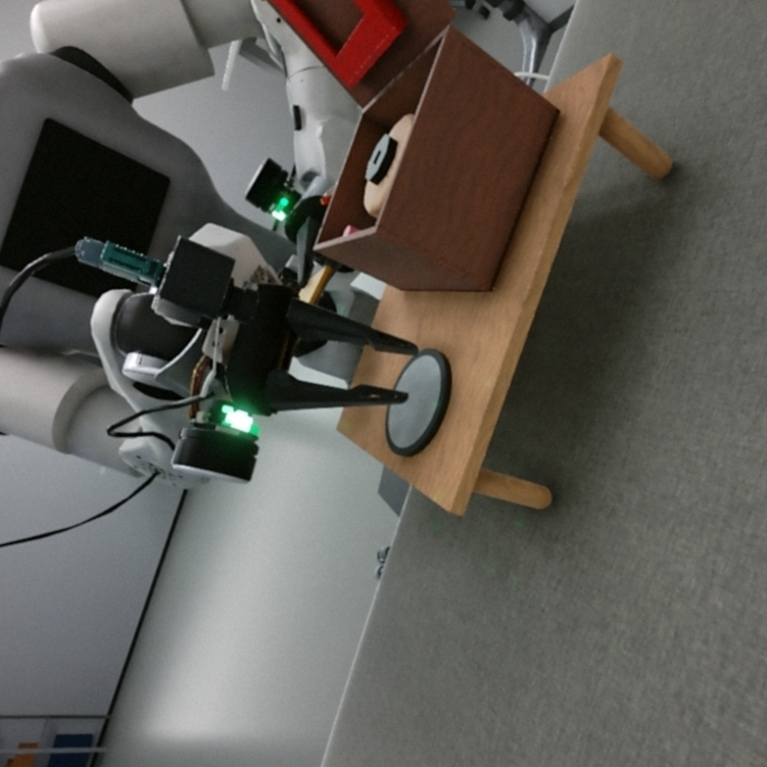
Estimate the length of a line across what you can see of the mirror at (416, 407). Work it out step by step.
Actual span ≈ 7.0 cm
Edges: (402, 456), (435, 349)
Span in pixels = √((435 - 402)² + (456 - 349)²) = 112 px
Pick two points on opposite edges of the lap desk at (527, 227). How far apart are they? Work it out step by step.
Actual span ≈ 24.9 cm
Edges: (430, 498), (585, 68)
Span in pixels = √((585 - 430)² + (498 - 68)²) = 457 px
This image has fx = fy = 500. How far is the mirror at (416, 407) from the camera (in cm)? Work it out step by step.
Depth = focal length · actual span / span in pixels = 500 · 7.0 / 112 = 31.2 cm
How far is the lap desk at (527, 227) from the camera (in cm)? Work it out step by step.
Depth = focal length · actual span / span in pixels = 500 · 24.9 / 457 = 27.2 cm
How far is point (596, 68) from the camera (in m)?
0.26
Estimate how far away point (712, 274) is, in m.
0.26
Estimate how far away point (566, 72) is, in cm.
46.3
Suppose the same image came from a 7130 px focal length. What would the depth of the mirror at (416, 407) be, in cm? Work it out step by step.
Depth = focal length · actual span / span in pixels = 7130 · 7.0 / 112 = 445.6 cm
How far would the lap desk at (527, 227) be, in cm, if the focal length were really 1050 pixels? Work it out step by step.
Depth = focal length · actual span / span in pixels = 1050 · 24.9 / 457 = 57.2 cm
